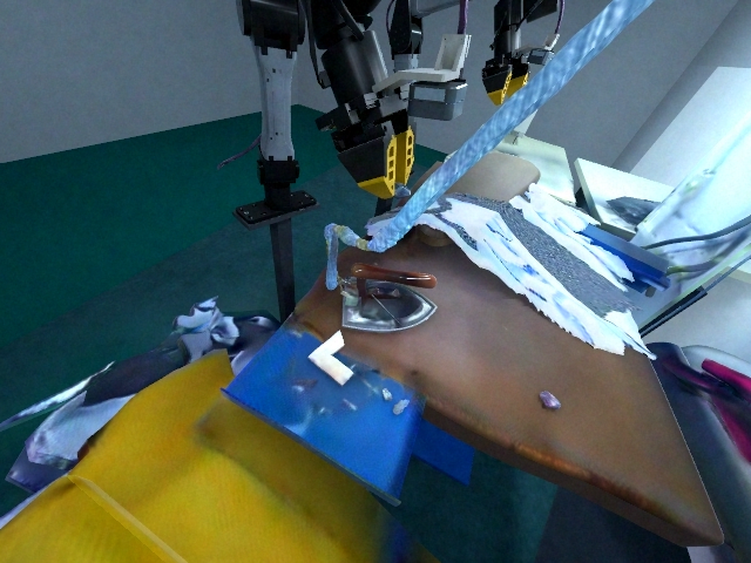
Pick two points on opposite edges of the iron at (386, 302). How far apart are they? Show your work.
True span ~ 11.9 cm
Edges: (382, 333), (391, 269)
Span in pixels = sqrt((391 - 382)**2 + (333 - 269)**2) = 65 px
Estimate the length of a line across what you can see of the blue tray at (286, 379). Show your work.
True span ~ 28.0 cm
Edges: (257, 353), (411, 452)
Span in pixels = sqrt((411 - 257)**2 + (452 - 353)**2) = 183 px
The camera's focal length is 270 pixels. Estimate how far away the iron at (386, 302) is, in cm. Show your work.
Depth = focal length * true span / span in pixels = 270 * 11.9 / 65 = 49.4 cm
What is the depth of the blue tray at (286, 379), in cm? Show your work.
Depth = focal length * true span / span in pixels = 270 * 28.0 / 183 = 41.3 cm
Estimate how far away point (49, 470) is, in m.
0.542
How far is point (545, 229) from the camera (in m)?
0.808
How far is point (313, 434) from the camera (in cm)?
37.6
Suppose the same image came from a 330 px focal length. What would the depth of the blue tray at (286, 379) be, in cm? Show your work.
Depth = focal length * true span / span in pixels = 330 * 28.0 / 183 = 50.5 cm
